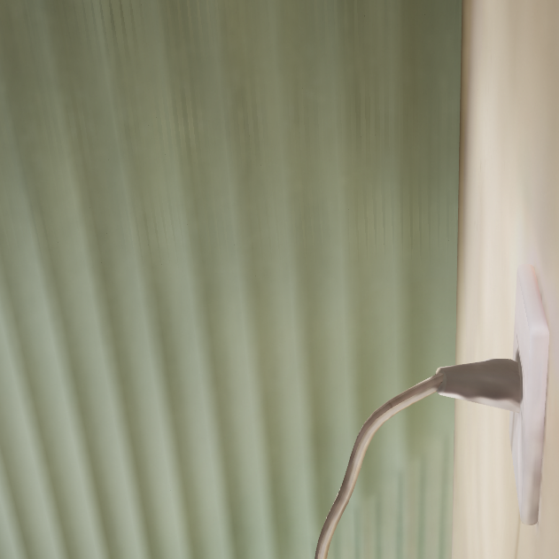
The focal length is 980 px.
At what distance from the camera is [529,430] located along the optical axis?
0.43m

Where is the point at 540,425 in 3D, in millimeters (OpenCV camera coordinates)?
(116, 65, 432)

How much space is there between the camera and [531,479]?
1.455 feet

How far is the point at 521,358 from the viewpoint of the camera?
45.4 centimetres

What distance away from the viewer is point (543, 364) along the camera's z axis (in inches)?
16.53

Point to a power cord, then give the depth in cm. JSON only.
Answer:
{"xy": [425, 386], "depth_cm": 47.6}

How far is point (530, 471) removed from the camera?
442 mm

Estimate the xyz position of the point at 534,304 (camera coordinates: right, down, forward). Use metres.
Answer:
(0.114, 0.011, 0.436)

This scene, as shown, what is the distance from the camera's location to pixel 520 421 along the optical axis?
0.46 m

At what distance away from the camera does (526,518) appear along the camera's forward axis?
0.45 metres

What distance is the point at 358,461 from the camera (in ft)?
1.65

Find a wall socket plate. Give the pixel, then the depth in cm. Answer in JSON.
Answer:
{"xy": [531, 309], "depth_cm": 43.2}
